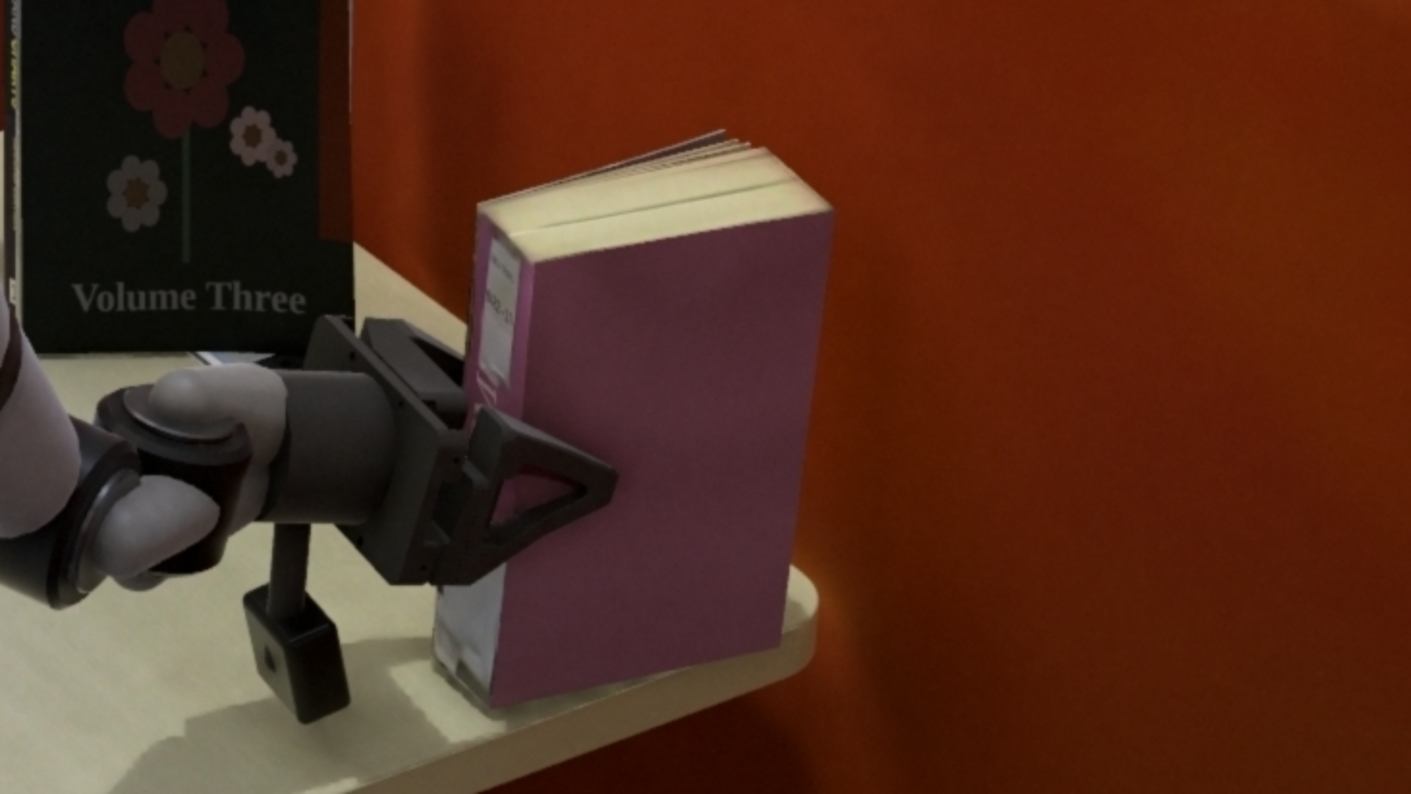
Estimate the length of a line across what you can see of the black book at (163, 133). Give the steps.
True span: about 14.4 cm
Endpoints: (15, 133), (351, 133)
Span in pixels = 351 - 15 = 336 px
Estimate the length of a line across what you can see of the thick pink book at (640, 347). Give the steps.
True span: about 21.2 cm
Endpoints: (605, 685), (662, 149)
Span in pixels = sqrt((662 - 605)^2 + (685 - 149)^2) = 539 px
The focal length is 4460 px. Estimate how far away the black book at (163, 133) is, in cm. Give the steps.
Depth = focal length * true span / span in pixels = 4460 * 14.4 / 336 = 191.1 cm
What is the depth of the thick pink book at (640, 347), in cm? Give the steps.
Depth = focal length * true span / span in pixels = 4460 * 21.2 / 539 = 175.4 cm
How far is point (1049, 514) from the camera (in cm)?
170.6
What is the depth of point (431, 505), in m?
1.635
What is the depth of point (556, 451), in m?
1.671
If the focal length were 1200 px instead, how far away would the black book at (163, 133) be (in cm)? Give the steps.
Depth = focal length * true span / span in pixels = 1200 * 14.4 / 336 = 51.4 cm
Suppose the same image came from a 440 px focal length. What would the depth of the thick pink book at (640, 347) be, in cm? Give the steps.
Depth = focal length * true span / span in pixels = 440 * 21.2 / 539 = 17.3 cm
